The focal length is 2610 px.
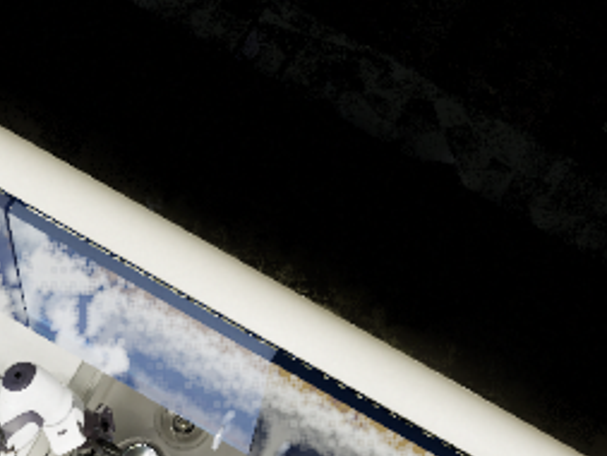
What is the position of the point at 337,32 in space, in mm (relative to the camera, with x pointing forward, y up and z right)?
(3584, 267, 46)

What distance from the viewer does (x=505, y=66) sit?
3586mm

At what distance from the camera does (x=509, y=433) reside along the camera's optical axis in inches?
140.40

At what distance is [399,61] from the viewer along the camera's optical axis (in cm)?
357.9

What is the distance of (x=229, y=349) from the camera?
3.90 m

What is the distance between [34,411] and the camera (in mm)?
4924

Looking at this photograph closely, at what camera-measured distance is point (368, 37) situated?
3585mm

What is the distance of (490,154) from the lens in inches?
146.45

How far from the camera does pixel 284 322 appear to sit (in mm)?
3685

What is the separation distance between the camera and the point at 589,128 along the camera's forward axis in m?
3.57
